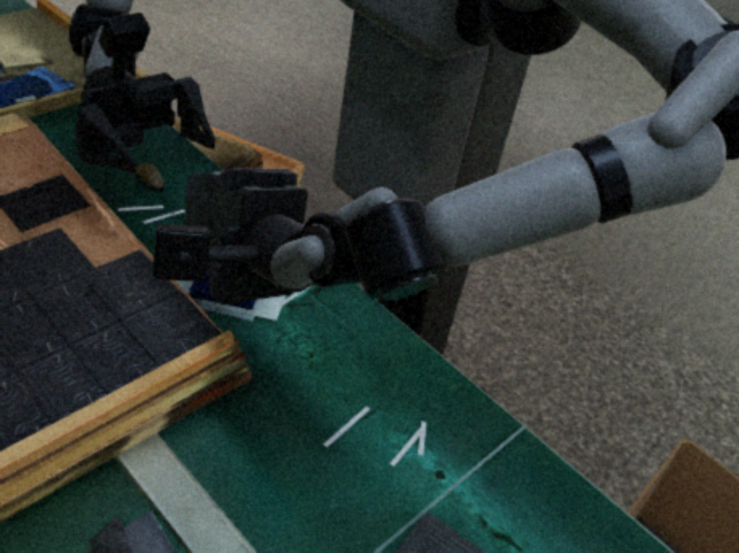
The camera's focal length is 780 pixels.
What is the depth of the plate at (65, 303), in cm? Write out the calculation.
Real size: about 5.4 cm
Opposite edges: (51, 325), (94, 291)
Size in the image = sqrt((94 - 51)^2 + (325 - 291)^2) = 55 px
Distance from the camera = focal length * real size / size in the image = 780 * 5.4 / 55 = 76.6 cm
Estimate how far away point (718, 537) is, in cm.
146.5
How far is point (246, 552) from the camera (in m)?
0.668
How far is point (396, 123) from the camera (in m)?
0.970
